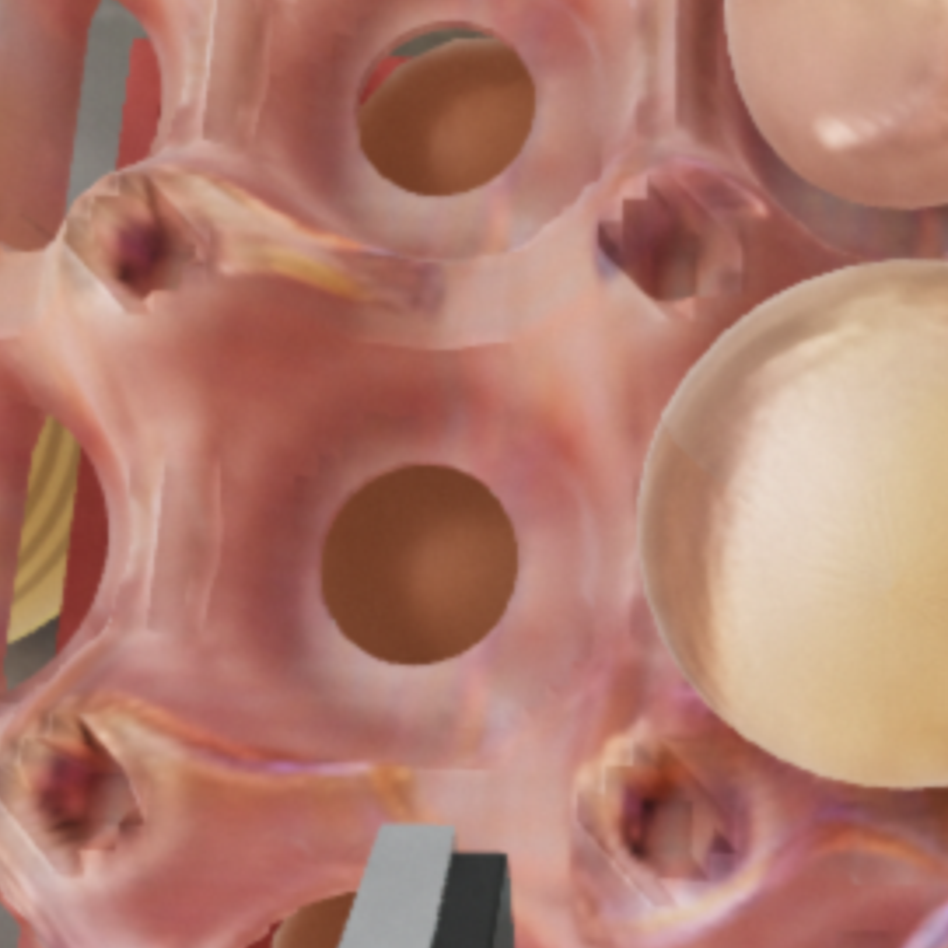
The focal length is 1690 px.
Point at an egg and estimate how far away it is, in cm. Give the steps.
Location: (911, 435)
Endpoints: (909, 259), (909, 786)
Size in pixels = 786 − 259 = 527 px
True size ≈ 4.0 cm
Distance from the camera = focal length × true size / size in pixels = 1690 × 4.0 / 527 = 12.8 cm
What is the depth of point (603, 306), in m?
0.15
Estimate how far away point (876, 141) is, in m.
0.15
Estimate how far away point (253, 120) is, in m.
0.17
